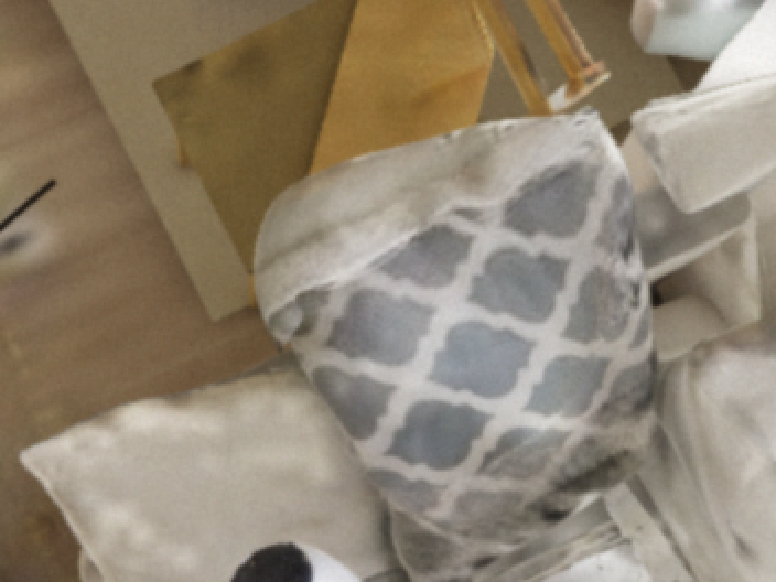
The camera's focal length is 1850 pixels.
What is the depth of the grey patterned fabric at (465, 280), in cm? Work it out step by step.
Real size: about 43.0 cm
Endpoints: (393, 148), (588, 504)
Size in the image = sqrt((588 - 393)^2 + (504 - 148)^2) = 406 px
Depth = focal length * real size / size in the image = 1850 * 43.0 / 406 = 195.9 cm
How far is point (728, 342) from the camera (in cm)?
174.9
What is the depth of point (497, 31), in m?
2.070
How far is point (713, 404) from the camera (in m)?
1.747
